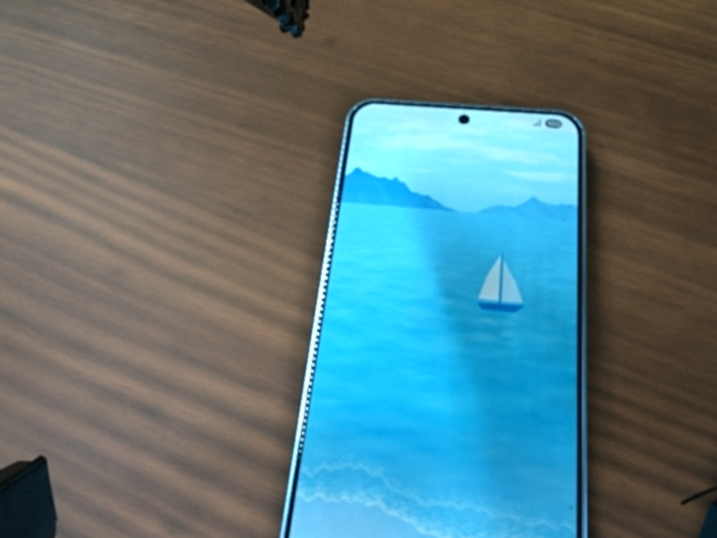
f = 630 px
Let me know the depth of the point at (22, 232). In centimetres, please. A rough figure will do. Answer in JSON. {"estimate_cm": 19}
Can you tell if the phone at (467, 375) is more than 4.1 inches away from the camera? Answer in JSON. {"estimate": true}
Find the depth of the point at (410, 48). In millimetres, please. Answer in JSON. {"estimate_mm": 210}
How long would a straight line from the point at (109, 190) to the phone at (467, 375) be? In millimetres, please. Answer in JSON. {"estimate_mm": 121}
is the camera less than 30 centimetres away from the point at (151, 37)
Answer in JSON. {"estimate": true}
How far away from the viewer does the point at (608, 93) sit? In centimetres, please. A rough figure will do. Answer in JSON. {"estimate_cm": 20}
